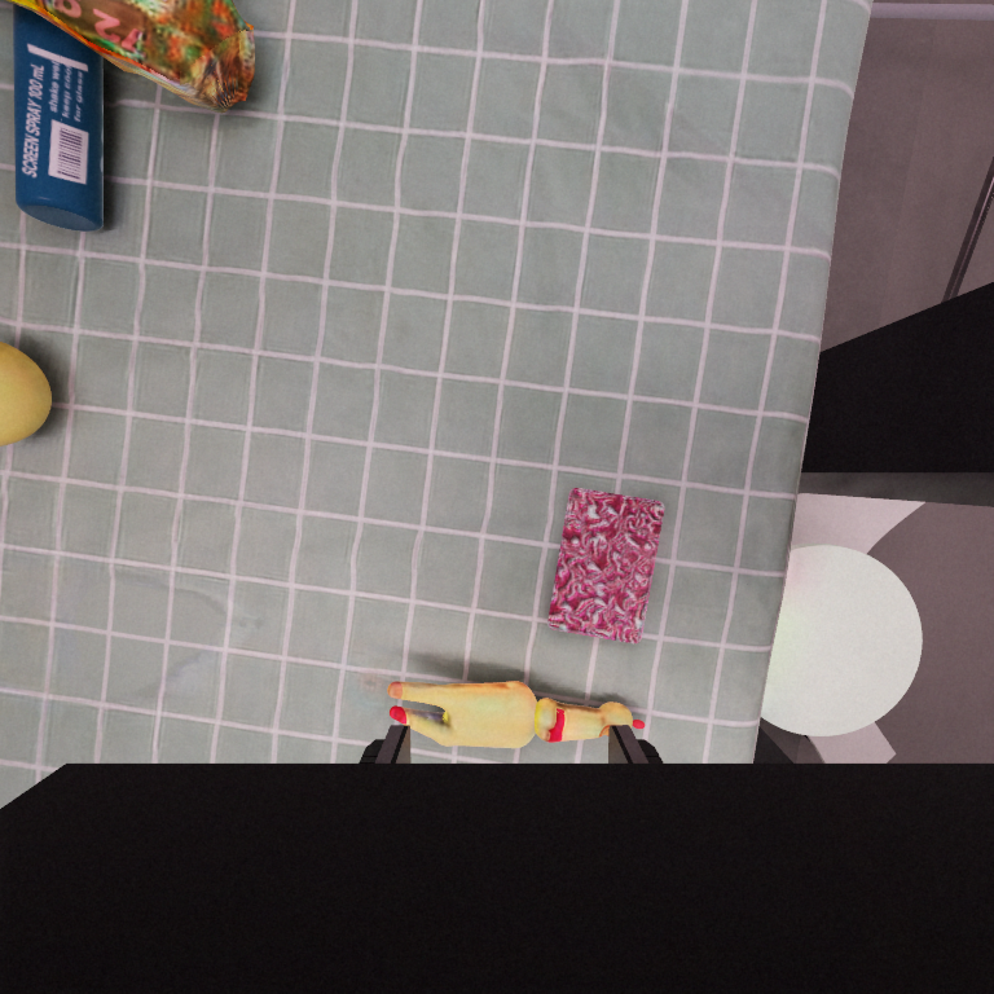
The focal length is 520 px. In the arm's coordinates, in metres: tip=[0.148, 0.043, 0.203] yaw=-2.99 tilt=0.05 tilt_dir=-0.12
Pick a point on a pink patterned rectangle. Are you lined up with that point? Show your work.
Pink patterned rectangle: at (612, 540)
Where the gripper would land: (514, 638)
Gap right in the picture ≈ 0.058 m
Gap up in the picture ≈ 0.062 m
Picture right, in the arm's axes = (cos(yaw), sin(yaw)) = (cos(-2.99), sin(-2.99)) = (-0.989, -0.151)
Picture up, in the arm's axes = (-sin(yaw), cos(yaw)) = (0.151, -0.989)
Move = gap right × picture right + gap up × picture up = 0.058 × (-0.989, -0.151) + 0.062 × (0.151, -0.989) = (-0.048, -0.070) m
New position = tip + move = (0.148, 0.043) + (-0.048, -0.070) = (0.100, -0.027) m
Length of the move = √((-0.048)² + (-0.070)²) = 0.085 m
Lined up (within 0.02 m)? 0.085 ≥ 0.02, so no
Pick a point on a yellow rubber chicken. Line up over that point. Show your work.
Yellow rubber chicken: at (505, 722)
Where the gripper would land: (514, 638)
Gap right in the picture ≈ -0.005 m
Gap up in the picture ≈ -0.039 m
Picture right, in the arm's axes = (cos(yaw), sin(yaw)) = (cos(-2.99), sin(-2.99)) = (-0.989, -0.151)
Picture up, in the arm's axes = (-sin(yaw), cos(yaw)) = (0.151, -0.989)
Move = gap right × picture right + gap up × picture up = -0.005 × (-0.989, -0.151) + (-0.039) × (0.151, -0.989) = (-0.001, 0.039) m
New position = tip + move = (0.148, 0.043) + (-0.001, 0.039) = (0.147, 0.082) m
Length of the move = √((-0.001)² + 0.039²) = 0.039 m
Lined up to begin with (within 0.02 m)? 0.039 ≥ 0.02, so no
